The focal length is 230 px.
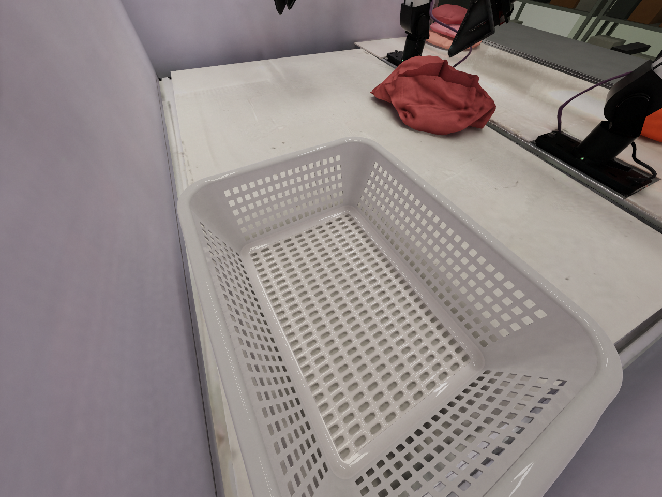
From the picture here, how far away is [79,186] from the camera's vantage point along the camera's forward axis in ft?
0.57

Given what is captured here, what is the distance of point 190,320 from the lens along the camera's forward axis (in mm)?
280

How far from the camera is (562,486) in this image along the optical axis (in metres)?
0.20

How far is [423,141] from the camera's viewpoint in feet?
1.75

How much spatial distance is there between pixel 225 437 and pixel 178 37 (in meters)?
1.05

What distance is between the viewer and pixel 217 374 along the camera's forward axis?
265 mm

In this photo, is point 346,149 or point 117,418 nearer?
point 117,418

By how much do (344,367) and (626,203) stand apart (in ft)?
1.95

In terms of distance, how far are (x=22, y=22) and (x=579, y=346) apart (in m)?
0.51

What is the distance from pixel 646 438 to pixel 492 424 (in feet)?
0.48

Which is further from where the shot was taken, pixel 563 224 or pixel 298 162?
pixel 563 224

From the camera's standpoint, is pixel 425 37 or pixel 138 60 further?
pixel 425 37

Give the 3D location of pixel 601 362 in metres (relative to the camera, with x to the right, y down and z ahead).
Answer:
(0.192, 0.081, 0.165)

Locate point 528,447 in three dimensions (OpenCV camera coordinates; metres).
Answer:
(0.119, 0.119, 0.139)

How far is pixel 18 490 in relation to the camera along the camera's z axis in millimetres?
82

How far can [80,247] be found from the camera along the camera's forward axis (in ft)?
0.50

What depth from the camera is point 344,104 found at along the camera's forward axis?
630mm
